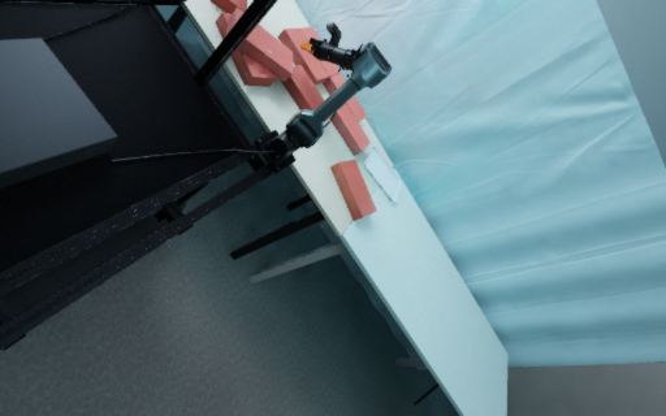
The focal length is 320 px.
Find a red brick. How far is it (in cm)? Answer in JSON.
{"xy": [253, 78], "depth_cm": 107.8}
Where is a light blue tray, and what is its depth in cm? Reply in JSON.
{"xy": [379, 170], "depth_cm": 158.3}
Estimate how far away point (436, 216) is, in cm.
180.4
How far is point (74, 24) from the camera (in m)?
0.763
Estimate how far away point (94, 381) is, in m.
1.128
